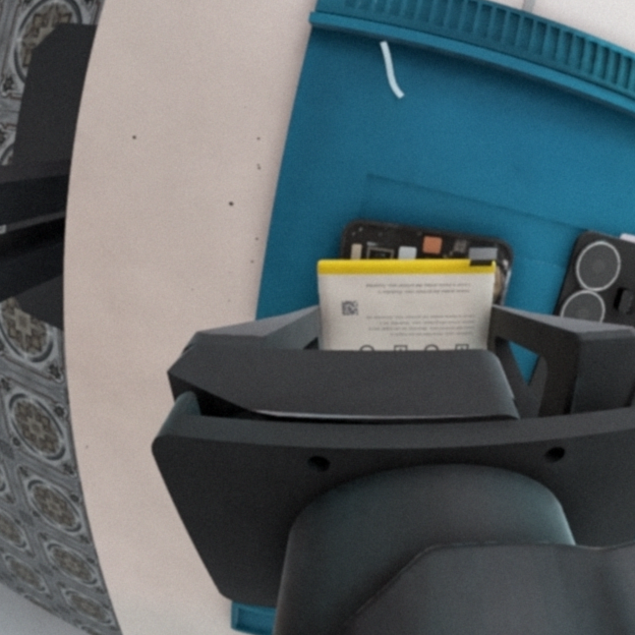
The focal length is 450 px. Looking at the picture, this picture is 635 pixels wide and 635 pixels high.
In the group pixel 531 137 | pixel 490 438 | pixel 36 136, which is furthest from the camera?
pixel 36 136

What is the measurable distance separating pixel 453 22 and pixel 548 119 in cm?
5.9

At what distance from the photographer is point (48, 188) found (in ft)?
1.592

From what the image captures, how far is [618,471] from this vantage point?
69 millimetres

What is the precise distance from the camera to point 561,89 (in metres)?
0.155

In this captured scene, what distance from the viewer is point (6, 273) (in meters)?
0.456

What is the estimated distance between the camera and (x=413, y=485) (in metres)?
0.067

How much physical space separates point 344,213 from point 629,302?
0.462 ft

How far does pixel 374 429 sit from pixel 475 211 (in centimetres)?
13.9

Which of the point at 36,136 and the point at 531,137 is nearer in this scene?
the point at 531,137

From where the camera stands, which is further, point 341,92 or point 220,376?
point 341,92

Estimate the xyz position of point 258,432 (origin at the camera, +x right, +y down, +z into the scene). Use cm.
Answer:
(-1.0, 2.0, 7.5)

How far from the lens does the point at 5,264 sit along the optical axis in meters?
0.450

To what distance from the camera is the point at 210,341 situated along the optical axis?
0.099 meters

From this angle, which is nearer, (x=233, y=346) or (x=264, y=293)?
(x=233, y=346)

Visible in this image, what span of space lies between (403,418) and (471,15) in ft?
0.558

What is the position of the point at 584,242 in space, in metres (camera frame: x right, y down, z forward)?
(0.119, -0.031, 0.175)

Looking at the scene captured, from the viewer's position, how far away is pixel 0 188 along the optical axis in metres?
0.400

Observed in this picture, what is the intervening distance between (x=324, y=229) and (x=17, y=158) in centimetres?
87.3

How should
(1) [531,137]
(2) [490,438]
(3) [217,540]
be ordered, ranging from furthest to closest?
(1) [531,137] > (3) [217,540] > (2) [490,438]

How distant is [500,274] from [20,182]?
1.673ft

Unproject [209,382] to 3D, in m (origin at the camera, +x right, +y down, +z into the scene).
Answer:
(-0.022, 0.014, 0.090)

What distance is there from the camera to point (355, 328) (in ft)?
0.559
